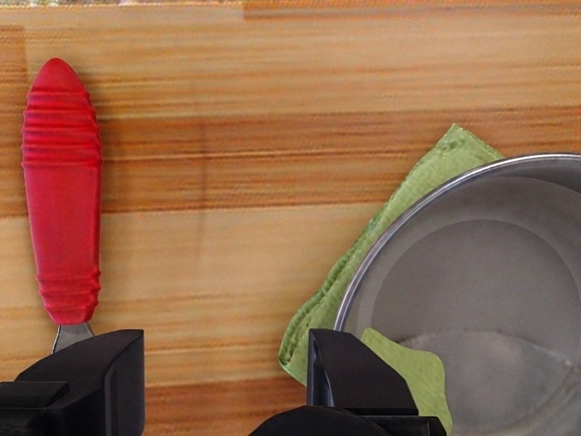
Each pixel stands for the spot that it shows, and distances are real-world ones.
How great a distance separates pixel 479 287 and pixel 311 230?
61mm

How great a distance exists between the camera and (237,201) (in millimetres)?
207

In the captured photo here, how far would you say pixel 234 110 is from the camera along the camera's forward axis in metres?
0.20

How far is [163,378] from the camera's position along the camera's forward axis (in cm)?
21.1

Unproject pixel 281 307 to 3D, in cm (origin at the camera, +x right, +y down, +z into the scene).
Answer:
(-0.3, 3.1, 21.2)

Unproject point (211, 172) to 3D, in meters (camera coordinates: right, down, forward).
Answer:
(-0.027, -0.015, 0.205)

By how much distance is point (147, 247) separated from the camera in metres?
0.21

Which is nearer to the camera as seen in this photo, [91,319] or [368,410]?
[368,410]

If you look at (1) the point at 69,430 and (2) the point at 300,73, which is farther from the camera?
(2) the point at 300,73

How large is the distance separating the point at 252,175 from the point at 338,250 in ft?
0.13

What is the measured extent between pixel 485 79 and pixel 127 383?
0.510 ft

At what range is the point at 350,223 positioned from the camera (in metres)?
0.21

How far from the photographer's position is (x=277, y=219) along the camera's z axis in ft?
0.69

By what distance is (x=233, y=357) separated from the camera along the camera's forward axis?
213 millimetres

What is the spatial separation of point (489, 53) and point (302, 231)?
0.09 meters

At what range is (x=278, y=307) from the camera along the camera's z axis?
0.696 feet

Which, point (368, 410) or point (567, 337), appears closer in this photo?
point (368, 410)
